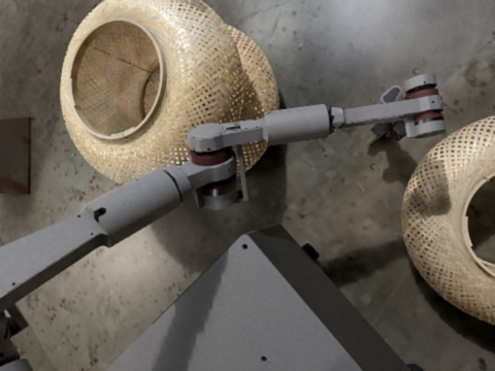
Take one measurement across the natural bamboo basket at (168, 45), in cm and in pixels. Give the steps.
Actual size ≈ 39.7 cm
Edge pixels: (59, 92), (244, 92)
Size in the image = 244 - 59 = 185 px
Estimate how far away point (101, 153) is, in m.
0.737
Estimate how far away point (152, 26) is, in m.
0.675
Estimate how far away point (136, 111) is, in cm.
95.0
